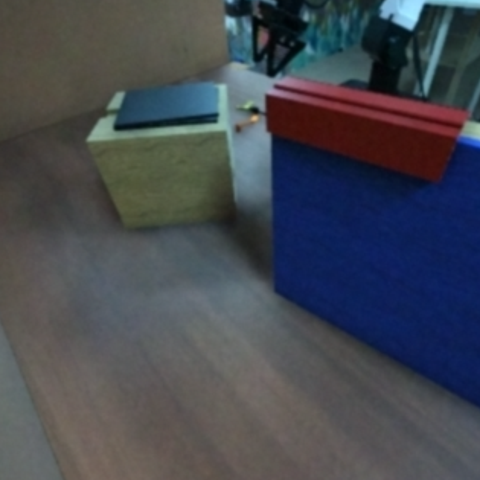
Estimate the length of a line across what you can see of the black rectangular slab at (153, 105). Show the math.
Physical size ≈ 13.0 cm
Edge pixels: (118, 110), (216, 98)
Size in the image = √((216 − 118)² + (110 − 98)²) = 99 px
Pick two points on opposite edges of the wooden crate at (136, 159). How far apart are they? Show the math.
Physical size ≈ 17.4 cm
Edge pixels: (96, 162), (233, 150)
Size in the image = √((233 − 96)² + (162 − 150)²) = 138 px
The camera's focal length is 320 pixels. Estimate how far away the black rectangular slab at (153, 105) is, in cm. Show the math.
Distance = focal length × physical size / size in the image = 320 × 13.0 / 99 = 42.0 cm
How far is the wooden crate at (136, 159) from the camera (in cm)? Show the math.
Distance = focal length × physical size / size in the image = 320 × 17.4 / 138 = 40.3 cm
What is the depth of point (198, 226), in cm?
48.1
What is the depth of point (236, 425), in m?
0.287
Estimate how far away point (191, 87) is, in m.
0.466
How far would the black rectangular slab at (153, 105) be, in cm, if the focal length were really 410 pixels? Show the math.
Distance = focal length × physical size / size in the image = 410 × 13.0 / 99 = 53.8 cm
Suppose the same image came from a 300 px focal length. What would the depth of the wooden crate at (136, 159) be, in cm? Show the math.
Distance = focal length × physical size / size in the image = 300 × 17.4 / 138 = 37.8 cm
